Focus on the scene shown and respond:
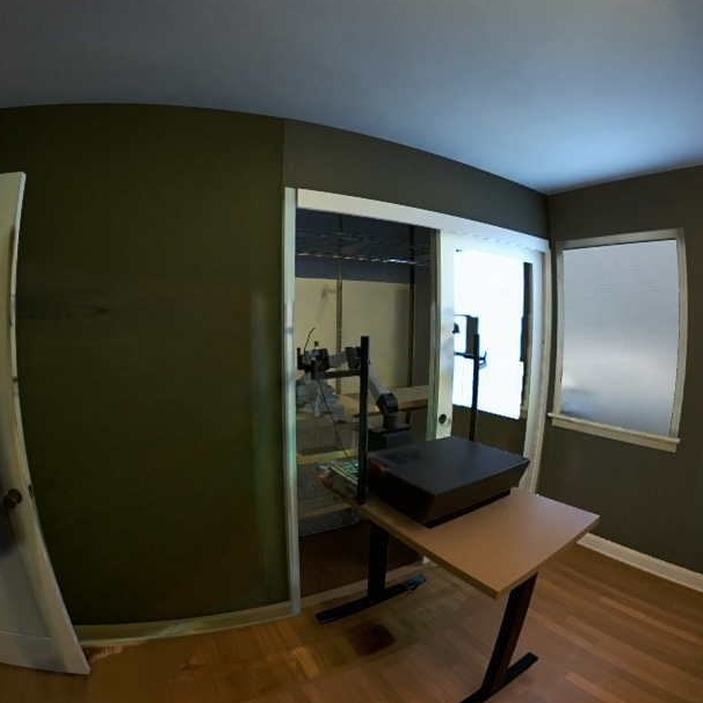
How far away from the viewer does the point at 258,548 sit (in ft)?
5.53

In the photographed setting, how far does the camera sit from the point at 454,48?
104.6 centimetres

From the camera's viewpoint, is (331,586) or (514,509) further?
(331,586)

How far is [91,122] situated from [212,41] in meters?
0.66

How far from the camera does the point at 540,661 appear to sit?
1.34 meters

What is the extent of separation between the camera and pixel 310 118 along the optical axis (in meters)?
1.61

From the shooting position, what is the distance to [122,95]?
47.07 inches

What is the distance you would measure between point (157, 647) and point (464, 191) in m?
2.87

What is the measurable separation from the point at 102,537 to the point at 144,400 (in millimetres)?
651

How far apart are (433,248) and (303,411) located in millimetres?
1112

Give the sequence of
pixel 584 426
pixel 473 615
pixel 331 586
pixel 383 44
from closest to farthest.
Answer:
pixel 383 44 → pixel 473 615 → pixel 331 586 → pixel 584 426

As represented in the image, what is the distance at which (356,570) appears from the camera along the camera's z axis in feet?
7.35

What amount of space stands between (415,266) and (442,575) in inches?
84.31

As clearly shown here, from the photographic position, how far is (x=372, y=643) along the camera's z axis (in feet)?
5.22

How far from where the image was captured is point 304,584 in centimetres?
207.5

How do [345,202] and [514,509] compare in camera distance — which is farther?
[345,202]

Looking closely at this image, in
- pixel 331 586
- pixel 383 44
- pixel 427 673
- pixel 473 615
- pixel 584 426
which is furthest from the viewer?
pixel 584 426

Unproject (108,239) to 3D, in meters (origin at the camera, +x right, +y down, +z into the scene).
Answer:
(-0.926, -0.426, 1.305)

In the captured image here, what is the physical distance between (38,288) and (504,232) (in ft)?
7.98

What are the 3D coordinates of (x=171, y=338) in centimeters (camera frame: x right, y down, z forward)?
(-69.8, -4.9, 145.6)

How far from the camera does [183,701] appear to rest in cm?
110.1

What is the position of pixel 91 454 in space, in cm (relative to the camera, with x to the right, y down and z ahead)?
(-102.1, 41.7, 132.8)
